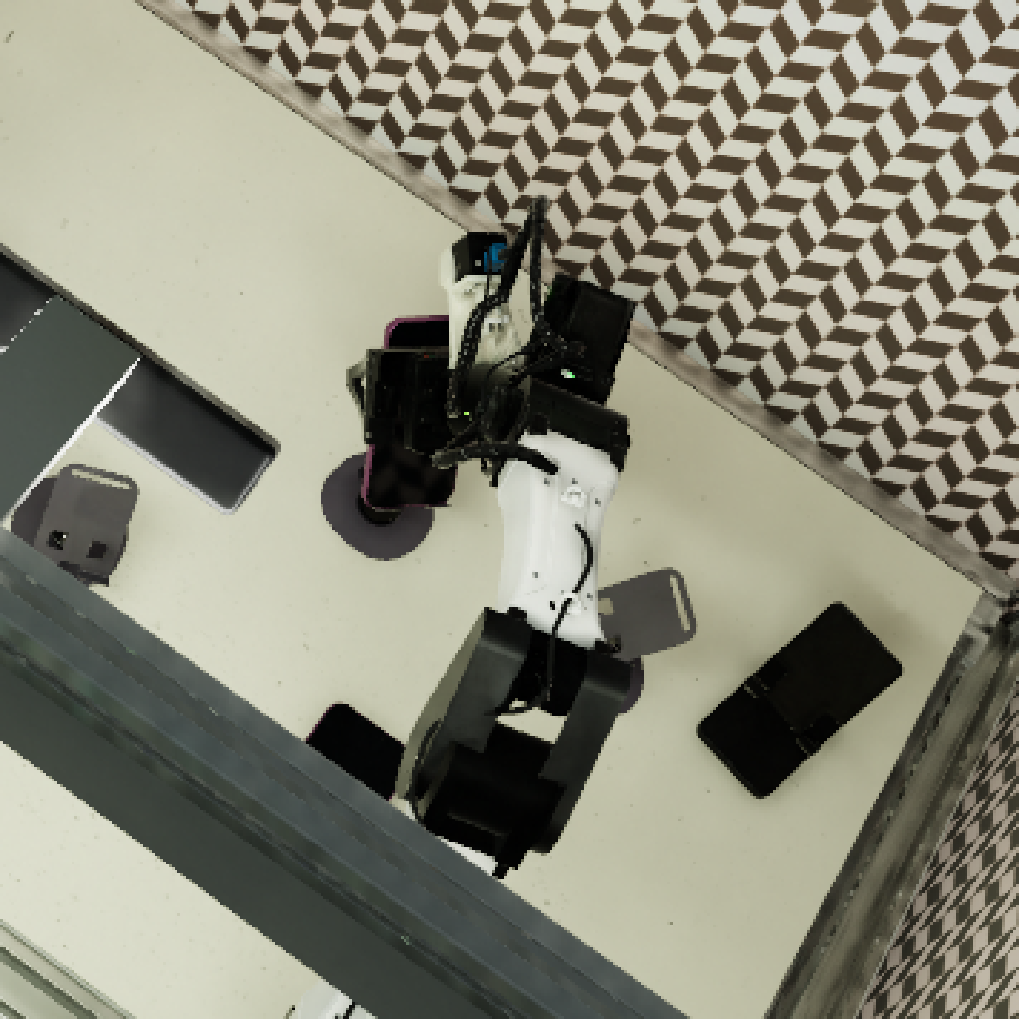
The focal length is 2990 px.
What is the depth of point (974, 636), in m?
2.302
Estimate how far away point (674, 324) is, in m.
2.361
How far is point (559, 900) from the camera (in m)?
2.076
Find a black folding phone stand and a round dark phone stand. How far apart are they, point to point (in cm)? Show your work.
Black folding phone stand: at (811, 671), depth ≈ 213.1 cm
Round dark phone stand: at (384, 533), depth ≈ 219.2 cm
Gap in the image plane ≈ 31.2 cm
Depth gap = 219.2 − 213.1 = 6.1 cm
Total distance = √(gap in the image plane² + depth gap²) = √(31.2² + 6.1²) = 31.8 cm
